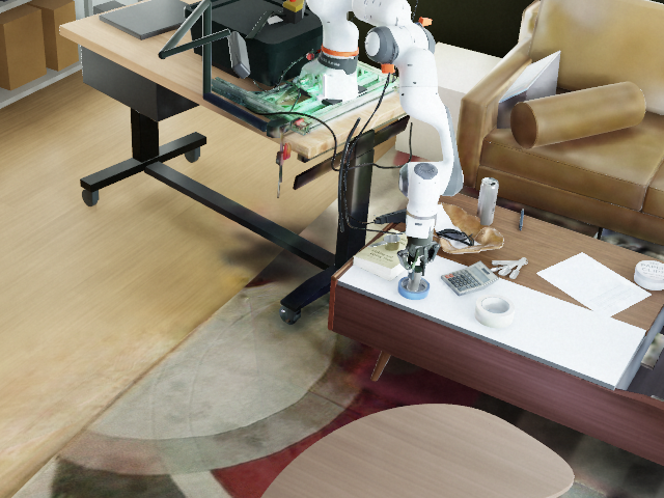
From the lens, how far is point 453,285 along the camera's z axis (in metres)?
3.331

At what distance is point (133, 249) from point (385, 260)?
1.199 metres

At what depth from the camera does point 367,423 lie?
104.00 inches

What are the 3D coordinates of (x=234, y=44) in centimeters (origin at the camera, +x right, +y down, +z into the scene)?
(-25.3, -53.4, 290.9)

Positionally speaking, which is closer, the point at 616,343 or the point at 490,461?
the point at 490,461

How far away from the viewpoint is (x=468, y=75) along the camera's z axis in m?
4.752

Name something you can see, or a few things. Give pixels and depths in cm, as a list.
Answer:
- bolster cushion (625,111): 414.3 cm
- silver metal cylinder (486,211): 361.1 cm
- long white strip (563,342): 314.7 cm
- white paper sheet (607,291): 337.4 cm

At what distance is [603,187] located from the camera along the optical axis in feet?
13.178

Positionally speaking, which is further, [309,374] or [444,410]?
[309,374]

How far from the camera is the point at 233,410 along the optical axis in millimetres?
3418

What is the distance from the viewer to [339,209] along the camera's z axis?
3.309m

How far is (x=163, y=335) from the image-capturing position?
12.256 ft

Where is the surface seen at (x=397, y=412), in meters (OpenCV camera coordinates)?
(0.158, 0.393, 2.681)

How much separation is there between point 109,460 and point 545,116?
1.942 m

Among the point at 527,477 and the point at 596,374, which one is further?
the point at 596,374

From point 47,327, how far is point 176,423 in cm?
67.4

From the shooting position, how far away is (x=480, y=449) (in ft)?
8.495

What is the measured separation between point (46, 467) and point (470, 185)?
1.946 meters
